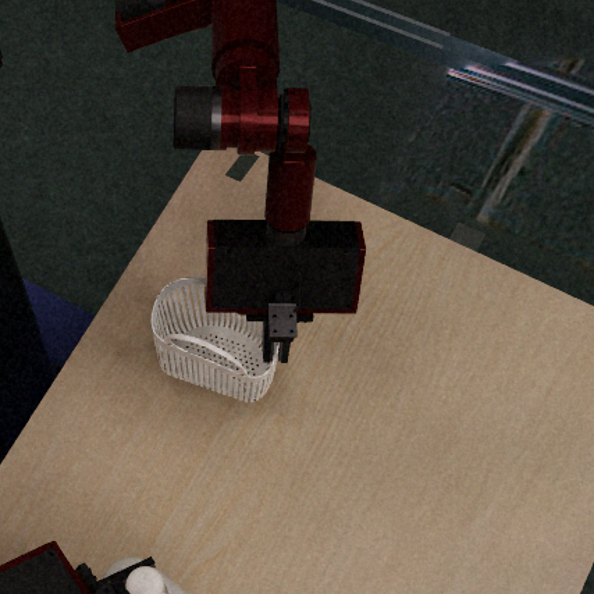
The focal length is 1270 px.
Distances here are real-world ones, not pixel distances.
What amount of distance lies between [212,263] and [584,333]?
48.3 cm

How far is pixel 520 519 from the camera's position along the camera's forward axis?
1.369 metres

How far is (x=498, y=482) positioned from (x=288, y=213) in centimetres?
41.3

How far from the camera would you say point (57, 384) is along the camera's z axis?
1.405 metres

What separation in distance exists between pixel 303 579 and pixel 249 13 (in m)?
0.581

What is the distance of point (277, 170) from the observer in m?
1.146

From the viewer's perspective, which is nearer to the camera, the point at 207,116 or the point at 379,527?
the point at 207,116

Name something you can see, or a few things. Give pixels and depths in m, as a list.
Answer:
- white plastic slotted basket (206,377): 1.329 m

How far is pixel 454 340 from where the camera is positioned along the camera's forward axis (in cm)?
145.0

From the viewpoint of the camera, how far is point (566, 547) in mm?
1359

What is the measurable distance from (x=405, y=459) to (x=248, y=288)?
0.294 metres

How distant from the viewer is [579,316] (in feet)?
4.822

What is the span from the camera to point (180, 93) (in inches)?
43.27

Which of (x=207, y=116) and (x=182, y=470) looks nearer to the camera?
(x=207, y=116)

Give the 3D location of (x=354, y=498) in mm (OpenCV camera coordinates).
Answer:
(60, 216, 1369)

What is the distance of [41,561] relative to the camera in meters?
1.030

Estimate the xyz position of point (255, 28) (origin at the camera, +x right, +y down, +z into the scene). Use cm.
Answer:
(-3.9, -25.0, 117.7)
